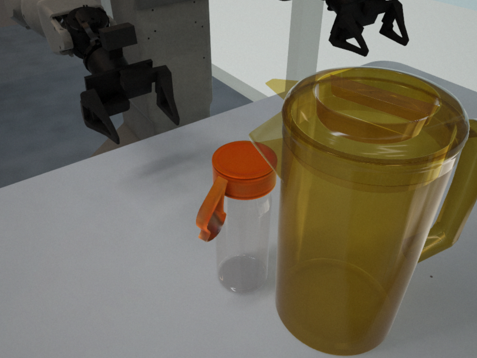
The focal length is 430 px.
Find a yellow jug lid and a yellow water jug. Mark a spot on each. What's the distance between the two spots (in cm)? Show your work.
Yellow jug lid: at (345, 107), depth ≈ 36.8 cm
Yellow water jug: at (329, 284), depth ≈ 39.9 cm
Gap in the image plane ≈ 16.0 cm
Depth gap = 39.9 − 36.8 = 3.1 cm
Total distance = √(gap in the image plane² + depth gap²) = √(16.0² + 3.1²) = 16.3 cm
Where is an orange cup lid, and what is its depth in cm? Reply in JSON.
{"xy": [231, 167], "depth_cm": 43.6}
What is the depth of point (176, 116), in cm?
61.5
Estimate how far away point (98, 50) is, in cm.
64.0
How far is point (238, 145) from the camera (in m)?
0.469
